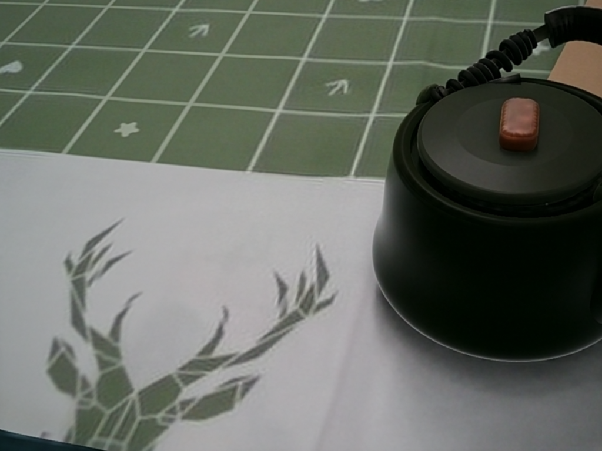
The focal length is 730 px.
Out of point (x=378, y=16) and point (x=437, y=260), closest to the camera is point (x=437, y=260).
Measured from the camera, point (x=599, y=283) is 9 inches away.
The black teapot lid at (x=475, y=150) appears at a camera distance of 9 inches.
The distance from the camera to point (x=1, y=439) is 10 inches.
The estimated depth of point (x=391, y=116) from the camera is 14 inches.
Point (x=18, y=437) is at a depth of 10 inches.
